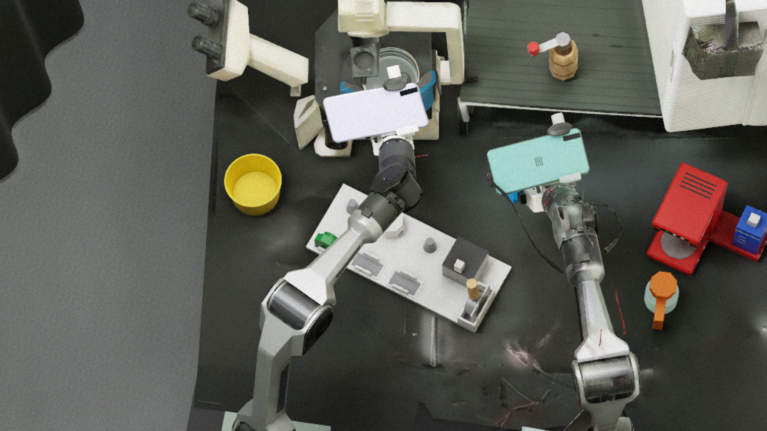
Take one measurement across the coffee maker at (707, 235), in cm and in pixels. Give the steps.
Real size ≈ 14.4 cm
Opposite edges: (690, 275), (724, 197)
Size in pixels = sqrt((724 - 690)^2 + (275 - 197)^2) = 85 px
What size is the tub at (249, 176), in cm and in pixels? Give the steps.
Real size ≈ 10.5 cm
Opposite edges: (252, 154), (252, 215)
Size in pixels = 215 - 154 = 61 px
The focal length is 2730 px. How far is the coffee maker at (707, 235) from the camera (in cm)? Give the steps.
Distance from the camera = focal length * real size / size in pixels = 2730 * 14.4 / 85 = 462.5 cm
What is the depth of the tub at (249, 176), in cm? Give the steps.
Distance from the camera = focal length * real size / size in pixels = 2730 * 10.5 / 61 = 469.9 cm
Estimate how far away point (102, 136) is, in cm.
555.1
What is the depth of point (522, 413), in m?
4.538
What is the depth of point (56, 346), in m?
5.387
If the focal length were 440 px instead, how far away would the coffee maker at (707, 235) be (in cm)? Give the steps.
Distance from the camera = focal length * real size / size in pixels = 440 * 14.4 / 85 = 74.5 cm
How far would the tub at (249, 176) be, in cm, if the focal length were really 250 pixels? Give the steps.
Distance from the camera = focal length * real size / size in pixels = 250 * 10.5 / 61 = 43.0 cm
